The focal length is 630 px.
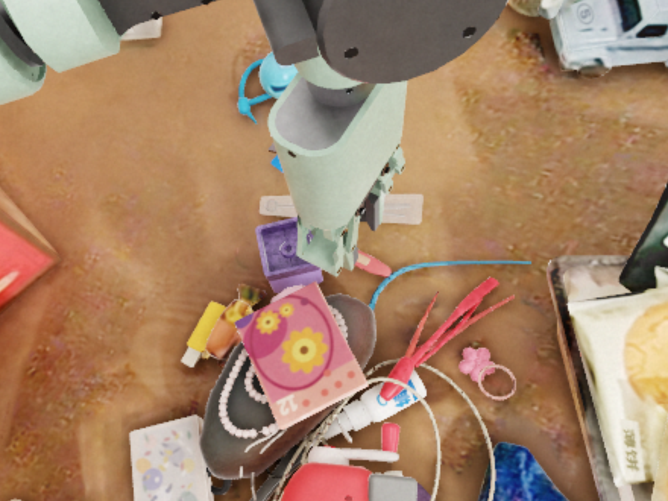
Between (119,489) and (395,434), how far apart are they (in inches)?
8.81

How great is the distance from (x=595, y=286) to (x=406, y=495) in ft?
0.665

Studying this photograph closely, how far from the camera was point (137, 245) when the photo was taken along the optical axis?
0.572 metres

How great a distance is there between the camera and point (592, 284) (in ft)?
1.512

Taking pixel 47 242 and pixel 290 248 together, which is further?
pixel 47 242

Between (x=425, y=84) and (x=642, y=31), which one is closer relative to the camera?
(x=642, y=31)

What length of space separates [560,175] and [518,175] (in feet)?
0.122

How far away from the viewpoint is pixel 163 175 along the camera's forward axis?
0.599 m

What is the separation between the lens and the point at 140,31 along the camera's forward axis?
65.2cm

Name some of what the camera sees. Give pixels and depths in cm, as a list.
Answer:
- pastel card pack (167, 454): 48.1 cm
- pink flowered square (307, 348): 45.0 cm
- red crank pencil sharpener (322, 494): 40.8 cm

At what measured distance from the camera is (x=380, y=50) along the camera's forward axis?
0.583ft

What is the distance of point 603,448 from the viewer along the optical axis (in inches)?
15.61

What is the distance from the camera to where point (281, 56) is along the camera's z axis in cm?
16.8

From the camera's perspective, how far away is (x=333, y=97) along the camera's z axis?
0.319 m

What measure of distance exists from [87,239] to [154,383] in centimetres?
15.4

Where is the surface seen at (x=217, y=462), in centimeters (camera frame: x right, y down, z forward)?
(-8.2, 15.0, 44.6)

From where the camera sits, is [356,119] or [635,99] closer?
[356,119]

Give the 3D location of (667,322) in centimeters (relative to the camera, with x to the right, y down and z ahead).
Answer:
(20.6, 4.5, 39.3)
